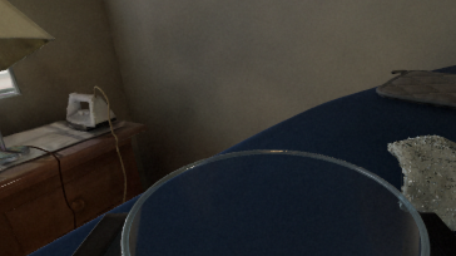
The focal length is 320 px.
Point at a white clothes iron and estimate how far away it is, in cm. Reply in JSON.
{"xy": [79, 118], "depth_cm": 122.4}
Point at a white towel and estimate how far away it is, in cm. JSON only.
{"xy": [432, 173], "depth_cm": 22.5}
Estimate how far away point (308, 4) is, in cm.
92.3
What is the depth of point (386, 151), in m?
0.36
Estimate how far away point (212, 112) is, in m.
1.33
